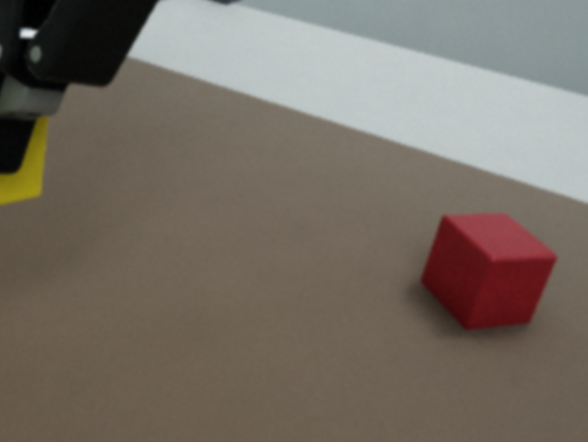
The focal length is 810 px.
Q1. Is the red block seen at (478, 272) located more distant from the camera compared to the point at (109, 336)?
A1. yes

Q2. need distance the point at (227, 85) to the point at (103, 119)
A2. 0.168 m

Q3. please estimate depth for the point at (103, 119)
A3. 0.628 m

